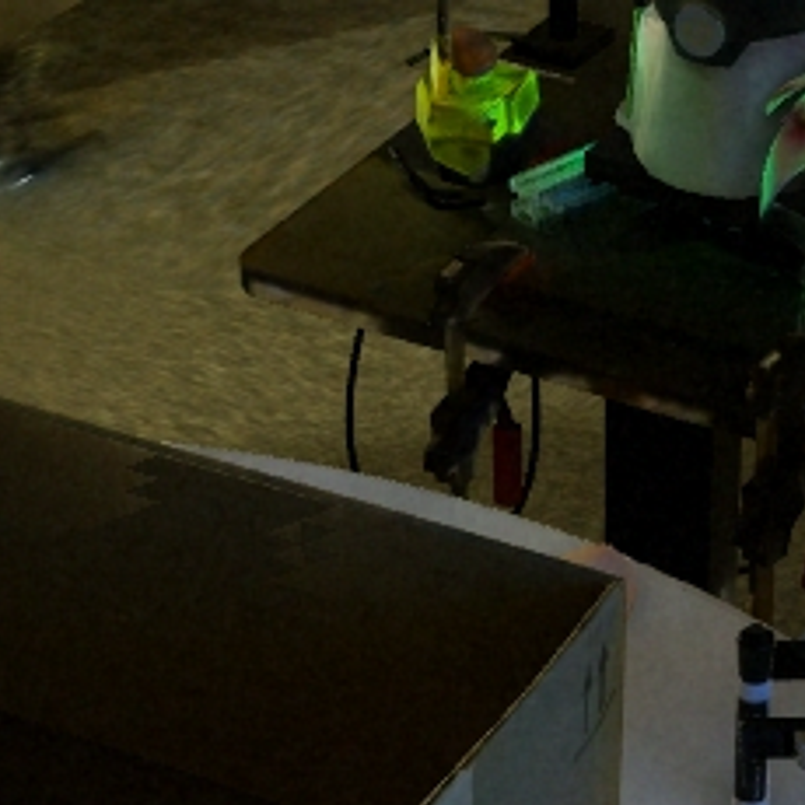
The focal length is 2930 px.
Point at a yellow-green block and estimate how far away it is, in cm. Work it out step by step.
Position in the image: (481, 106)
Edges: (477, 28), (477, 188)
Size in pixels = 188 - 28 = 160 px
Real size: about 10.8 cm
Depth = focal length * real size / size in pixels = 2930 * 10.8 / 160 = 197.8 cm
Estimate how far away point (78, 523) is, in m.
1.342
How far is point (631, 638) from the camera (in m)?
1.616
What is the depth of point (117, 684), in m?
1.381
